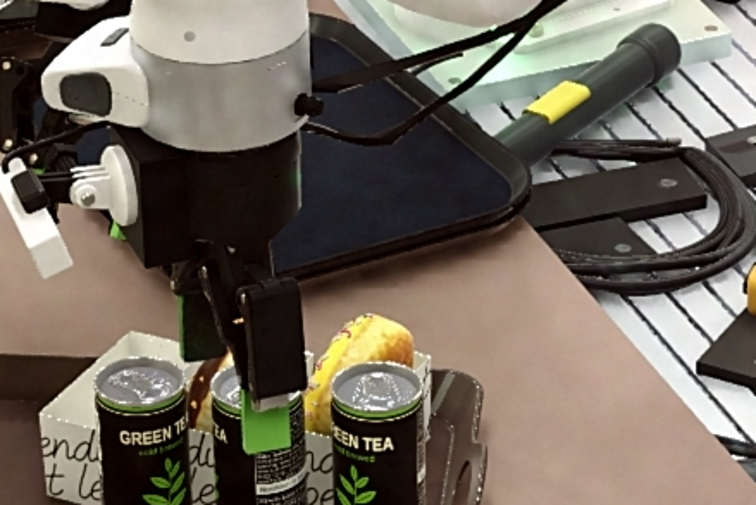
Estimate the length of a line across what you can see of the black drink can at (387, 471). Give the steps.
Actual size ~ 5.2 cm
Edge pixels: (332, 472), (424, 471)
Size in pixels = sqrt((424 - 332)**2 + (472 - 471)**2) = 92 px
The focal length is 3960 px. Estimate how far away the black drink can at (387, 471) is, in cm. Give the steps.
Depth = focal length * actual size / size in pixels = 3960 * 5.2 / 92 = 223.8 cm
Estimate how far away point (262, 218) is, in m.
1.952
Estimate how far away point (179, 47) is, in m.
1.897
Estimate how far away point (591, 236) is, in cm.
288.6
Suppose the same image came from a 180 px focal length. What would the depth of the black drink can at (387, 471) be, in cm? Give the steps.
Depth = focal length * actual size / size in pixels = 180 * 5.2 / 92 = 10.2 cm
